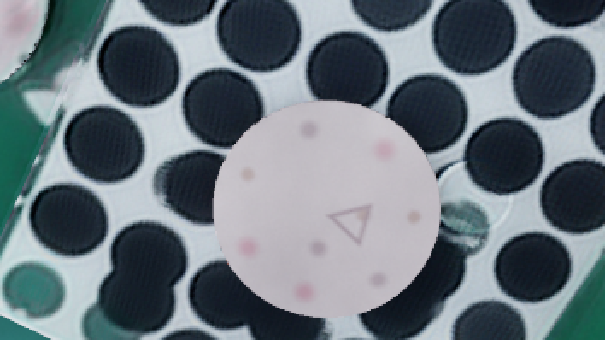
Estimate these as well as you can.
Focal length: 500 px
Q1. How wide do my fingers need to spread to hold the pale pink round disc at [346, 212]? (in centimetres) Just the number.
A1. 5.0

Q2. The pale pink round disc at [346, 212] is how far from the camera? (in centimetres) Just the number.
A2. 10.8

